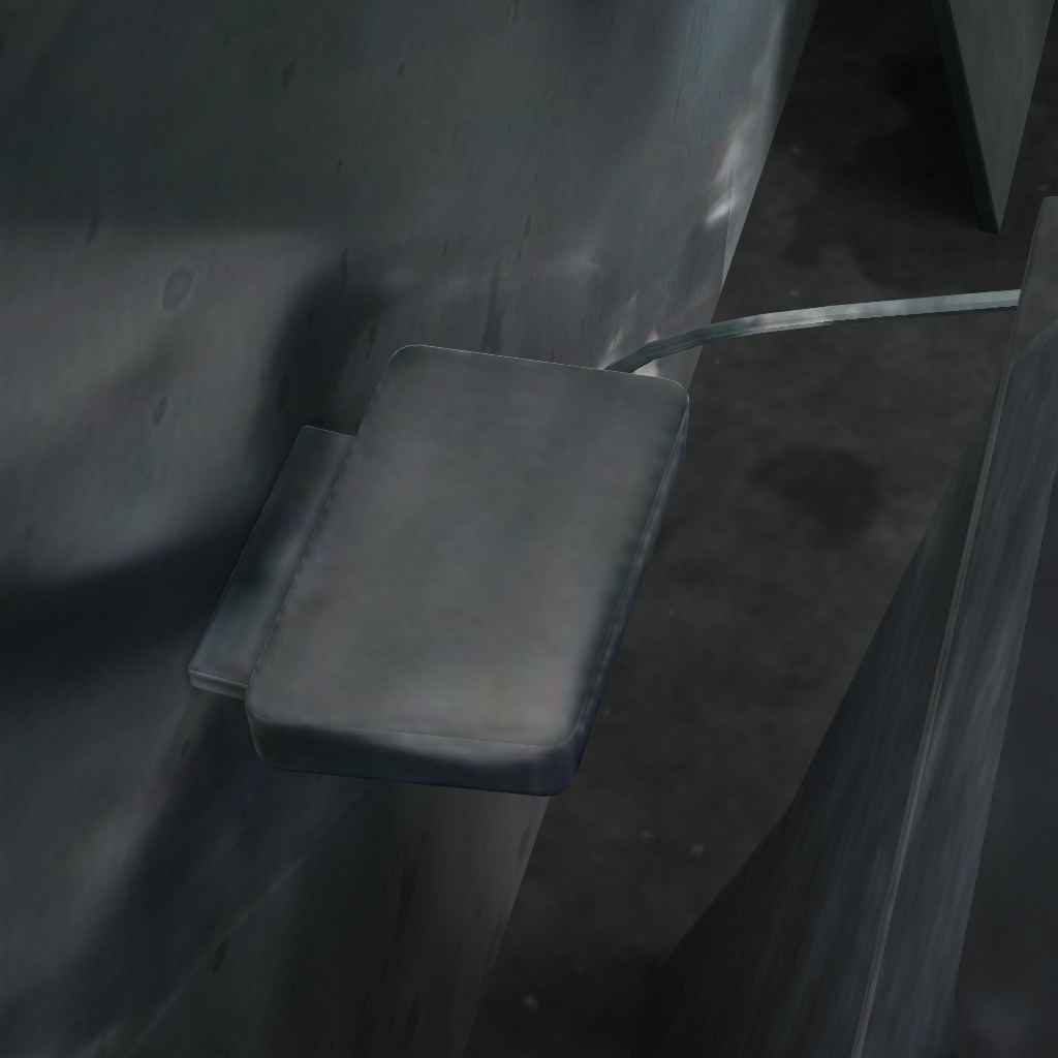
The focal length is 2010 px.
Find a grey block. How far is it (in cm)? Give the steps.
Location: (382, 634)
Edge pixels: (319, 521), (627, 626)
Size in the image = √((627 − 319)² + (626 − 521)²) = 325 px
Real size ≈ 8.7 cm
Depth = focal length × real size / size in the image = 2010 × 8.7 / 325 = 53.8 cm
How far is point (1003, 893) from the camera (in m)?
0.363
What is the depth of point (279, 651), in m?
0.513
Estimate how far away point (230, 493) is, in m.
0.548
